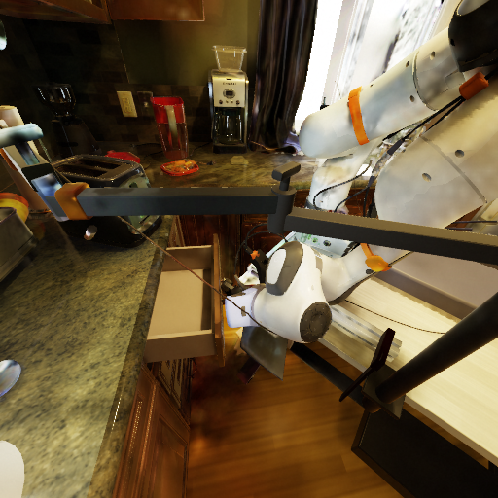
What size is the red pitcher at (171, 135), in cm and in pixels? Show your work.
Actual size ≈ 31.0 cm
Edge pixels: (166, 96), (175, 159)
Size in the image = √((175 − 166)² + (159 − 96)²) = 64 px
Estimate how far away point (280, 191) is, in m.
0.204
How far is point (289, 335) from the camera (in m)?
0.352
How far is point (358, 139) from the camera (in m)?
0.466
